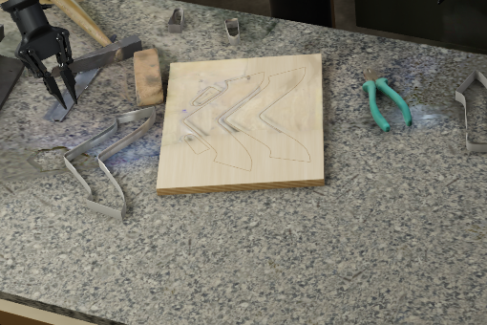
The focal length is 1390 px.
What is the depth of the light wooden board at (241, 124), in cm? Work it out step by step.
Actual size ≈ 26.7 cm
Edge pixels: (163, 129), (322, 119)
Size in the image = √((322 - 163)² + (129 - 119)²) = 159 px
Depth = focal length · actual size / size in the image = 1390 · 26.7 / 159 = 233.4 cm
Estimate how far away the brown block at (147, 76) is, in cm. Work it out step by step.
Actual size ≈ 4.6 cm
Edge pixels: (134, 78), (161, 75)
Size in the image = √((161 - 134)² + (78 - 75)²) = 27 px
Depth = focal length · actual size / size in the image = 1390 · 4.6 / 27 = 236.8 cm
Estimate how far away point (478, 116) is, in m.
2.321
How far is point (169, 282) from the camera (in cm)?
208.6
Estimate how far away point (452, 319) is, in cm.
198.6
